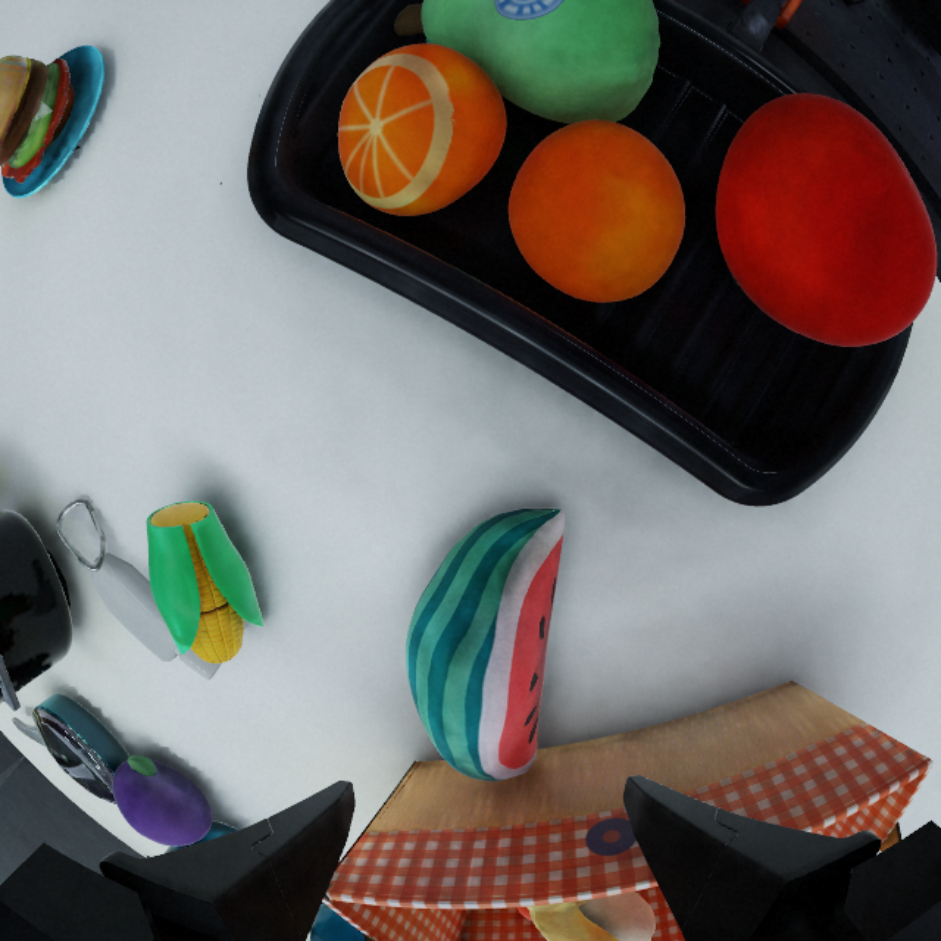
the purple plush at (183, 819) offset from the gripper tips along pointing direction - 9.6 cm.
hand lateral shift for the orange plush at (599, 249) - 2.9 cm right.
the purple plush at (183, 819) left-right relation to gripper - Left.
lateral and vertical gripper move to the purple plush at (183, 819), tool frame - 21.1 cm left / 15.7 cm down.
